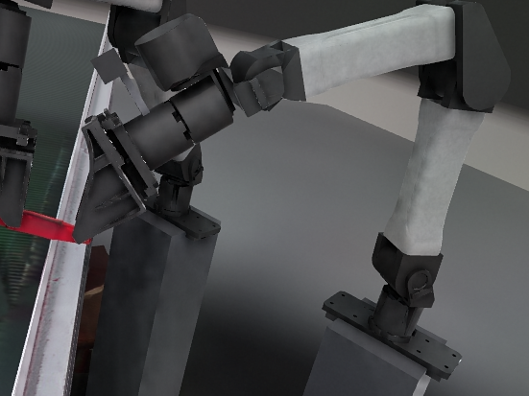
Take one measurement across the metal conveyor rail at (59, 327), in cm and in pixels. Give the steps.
Physical span ≈ 3.8 cm
Endpoints: (38, 323), (73, 330)
Span in pixels = √((73 − 38)² + (330 − 323)²) = 36 px
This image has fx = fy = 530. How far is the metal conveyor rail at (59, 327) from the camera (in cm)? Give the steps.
Distance from the camera = focal length × physical span ÷ span in pixels = 530 × 3.8 ÷ 36 = 55.9 cm
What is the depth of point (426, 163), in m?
0.651
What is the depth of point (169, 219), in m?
0.953
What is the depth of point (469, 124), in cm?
62.7
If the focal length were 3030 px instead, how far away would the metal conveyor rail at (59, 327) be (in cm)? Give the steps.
Distance from the camera = focal length × physical span ÷ span in pixels = 3030 × 3.8 ÷ 36 = 319.8 cm
